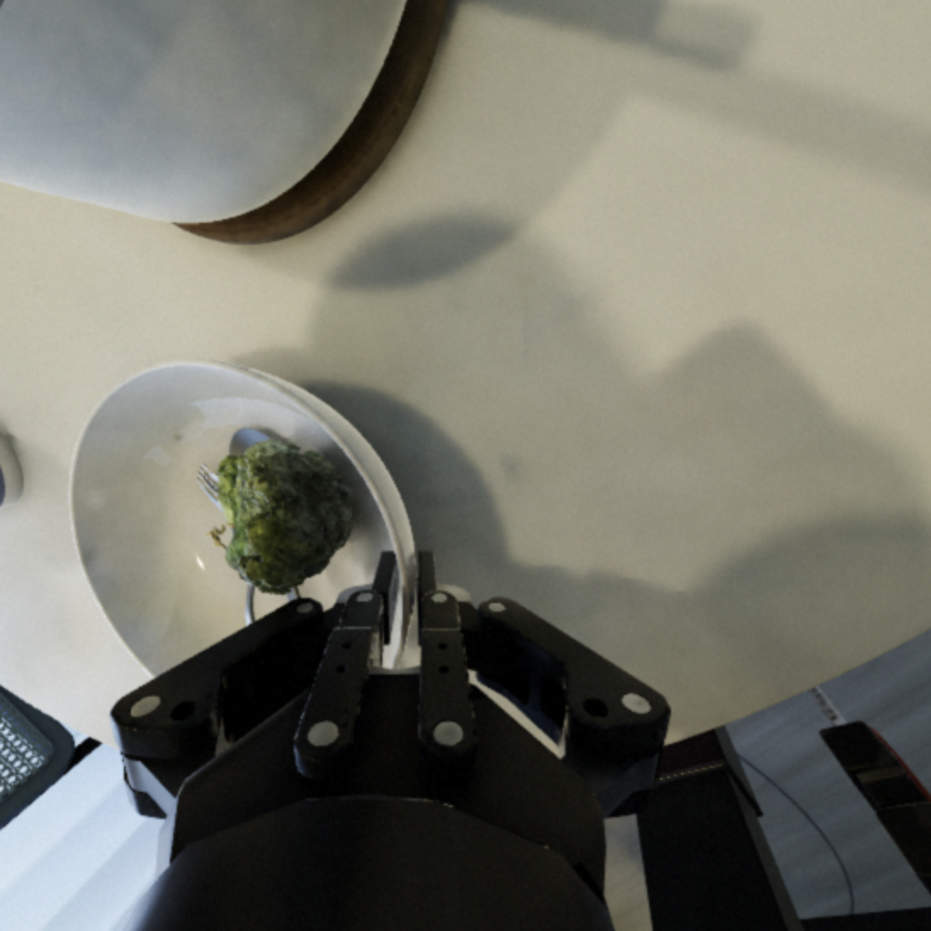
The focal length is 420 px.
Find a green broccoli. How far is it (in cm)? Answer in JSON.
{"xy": [298, 525], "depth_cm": 16.6}
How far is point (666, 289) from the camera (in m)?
0.16
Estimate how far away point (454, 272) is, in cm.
17.7
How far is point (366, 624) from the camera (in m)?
0.13
